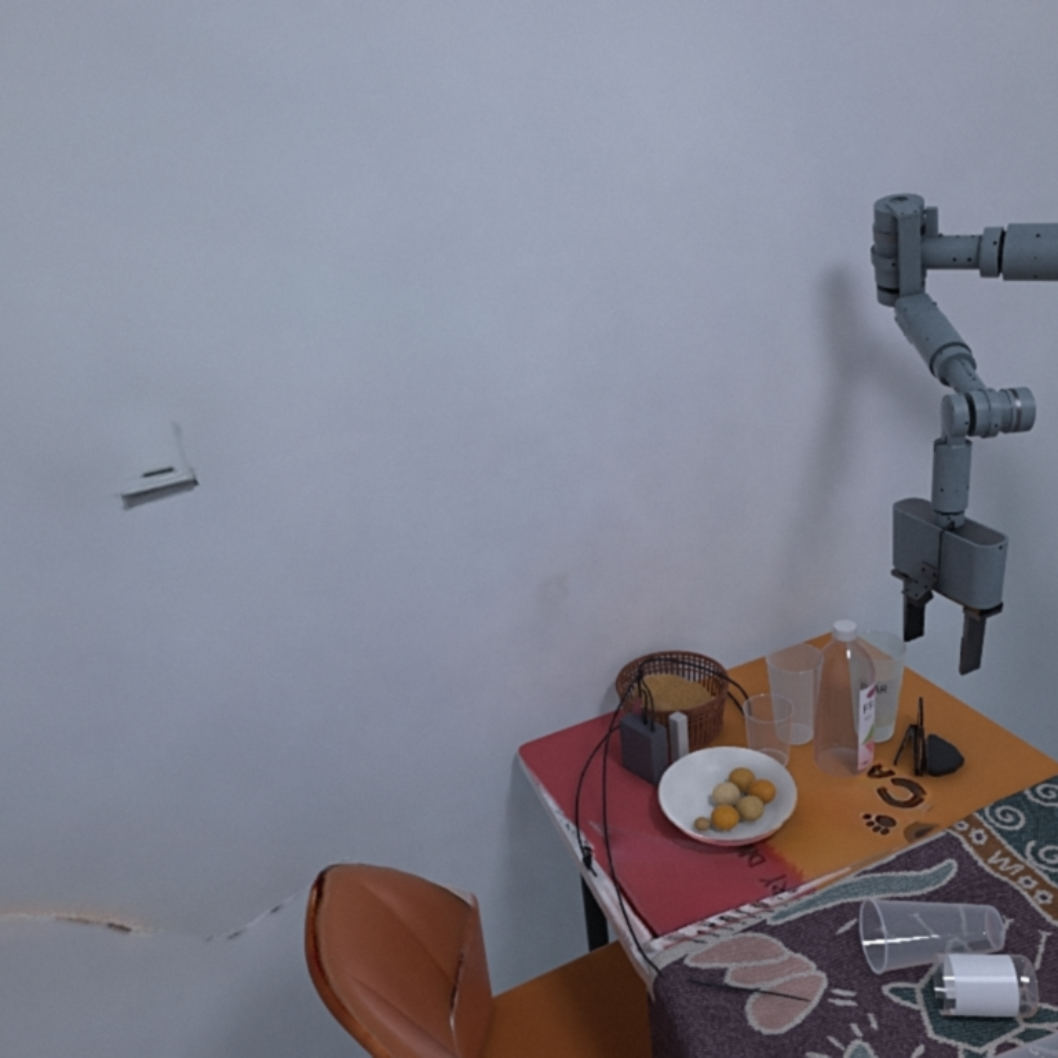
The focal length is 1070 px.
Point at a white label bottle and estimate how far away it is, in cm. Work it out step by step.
Pixel: (1009, 988)
Opposite edges: (934, 984), (1037, 986)
Span in pixels = √((1037 - 934)² + (986 - 984)²) = 103 px
True span ≈ 10.9 cm
Distance = focal length · true span / span in pixels = 1070 · 10.9 / 103 = 113.2 cm
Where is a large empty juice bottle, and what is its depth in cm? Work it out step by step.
Pixel: (832, 739)
Opposite edges: (812, 706), (874, 706)
Span in pixels = 874 - 812 = 62 px
True span ≈ 8.3 cm
Distance = focal length · true span / span in pixels = 1070 · 8.3 / 62 = 143.2 cm
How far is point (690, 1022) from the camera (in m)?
1.148
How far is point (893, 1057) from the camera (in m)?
1.091
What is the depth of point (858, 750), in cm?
149.2
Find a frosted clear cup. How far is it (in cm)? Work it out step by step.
Pixel: (897, 923)
Opposite edges: (861, 937), (998, 912)
Span in pixels = √((998 - 861)² + (937 - 912)²) = 139 px
True span ≈ 15.3 cm
Distance = focal length · true span / span in pixels = 1070 · 15.3 / 139 = 117.8 cm
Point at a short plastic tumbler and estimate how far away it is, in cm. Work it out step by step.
Pixel: (765, 730)
Opposite edges: (764, 753), (769, 694)
Span in pixels = √((769 - 764)² + (753 - 694)²) = 59 px
True span ≈ 8.7 cm
Distance = focal length · true span / span in pixels = 1070 · 8.7 / 59 = 157.8 cm
